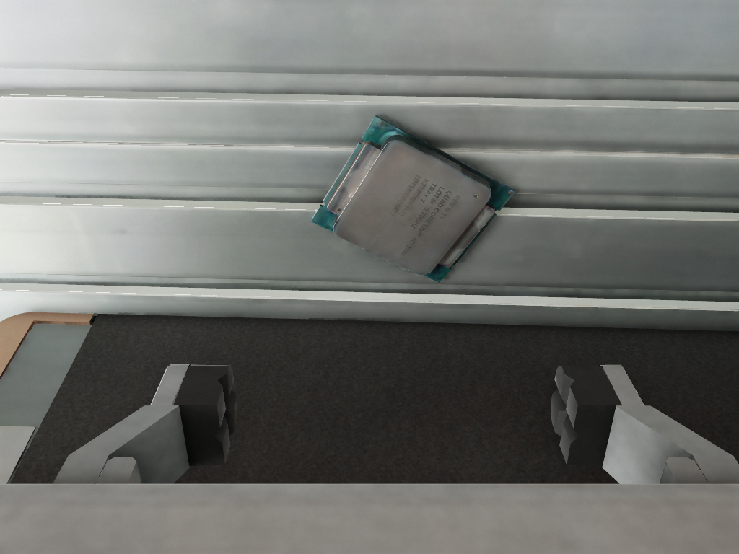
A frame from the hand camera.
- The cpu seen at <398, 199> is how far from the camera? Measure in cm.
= 22.2
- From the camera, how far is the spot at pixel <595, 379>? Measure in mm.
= 155
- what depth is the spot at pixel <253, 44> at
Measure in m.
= 0.197
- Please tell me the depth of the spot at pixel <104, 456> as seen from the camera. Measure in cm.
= 13.1
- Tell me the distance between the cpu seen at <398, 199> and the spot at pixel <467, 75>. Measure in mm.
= 45
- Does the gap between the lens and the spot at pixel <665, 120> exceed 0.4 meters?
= No.
